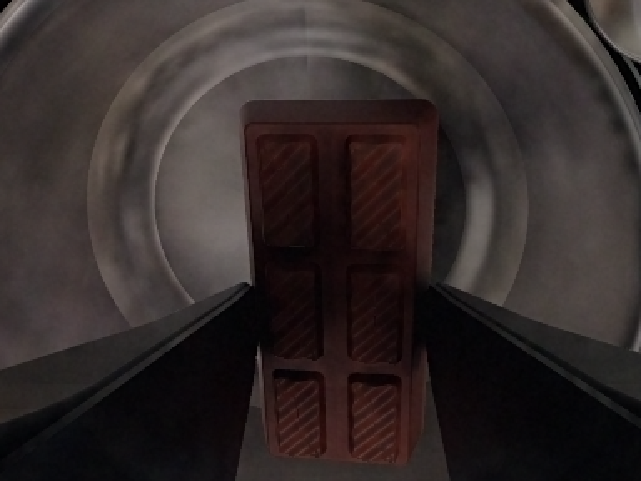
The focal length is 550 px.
distance camera to the brown chocolate bar at (x=319, y=324) (cm) = 9.8
the brown chocolate bar at (x=319, y=324) to the point at (x=451, y=182) dist (cm) = 5.3
the point at (x=4, y=226) rearward offset from the point at (x=20, y=468) (cm) = 6.9
the point at (x=323, y=50) z distance from camera (cm) = 12.0
